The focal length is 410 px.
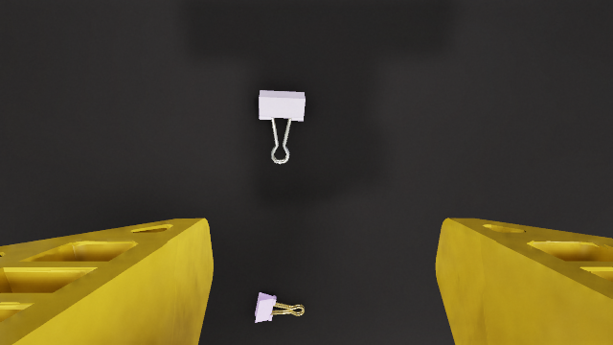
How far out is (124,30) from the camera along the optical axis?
16.8cm

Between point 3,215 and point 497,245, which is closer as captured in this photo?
point 497,245

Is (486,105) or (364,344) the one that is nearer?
(486,105)

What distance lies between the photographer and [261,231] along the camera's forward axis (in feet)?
0.694

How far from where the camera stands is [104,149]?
0.189 metres

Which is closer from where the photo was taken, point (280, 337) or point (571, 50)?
point (571, 50)

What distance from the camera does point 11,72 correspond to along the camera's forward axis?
17.2cm

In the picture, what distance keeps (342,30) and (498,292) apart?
136 millimetres

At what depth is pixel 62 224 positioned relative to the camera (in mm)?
204

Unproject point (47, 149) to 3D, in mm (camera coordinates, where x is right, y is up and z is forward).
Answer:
(-117, 10, 187)

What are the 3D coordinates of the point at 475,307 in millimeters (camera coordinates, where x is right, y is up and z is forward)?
(29, -23, 70)

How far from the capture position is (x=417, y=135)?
0.638 feet

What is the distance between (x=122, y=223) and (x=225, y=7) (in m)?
0.116

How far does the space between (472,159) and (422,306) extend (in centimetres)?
9.3

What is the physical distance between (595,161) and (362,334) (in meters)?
0.155

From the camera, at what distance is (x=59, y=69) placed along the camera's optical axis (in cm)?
17.3

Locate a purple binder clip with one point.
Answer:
(287, 107)

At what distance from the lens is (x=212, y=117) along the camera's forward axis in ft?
0.608
